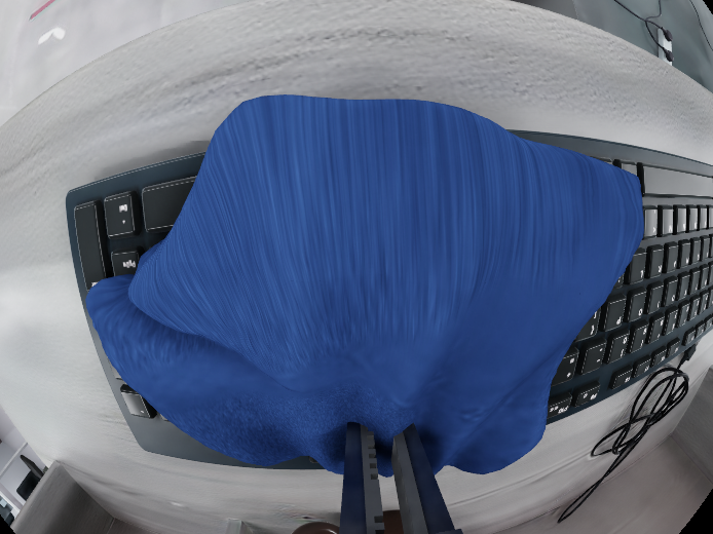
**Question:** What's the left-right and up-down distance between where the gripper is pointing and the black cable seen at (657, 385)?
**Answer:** Right by 9.2 inches, down by 2.0 inches

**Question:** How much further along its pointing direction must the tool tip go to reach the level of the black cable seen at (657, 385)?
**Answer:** 1.1 inches

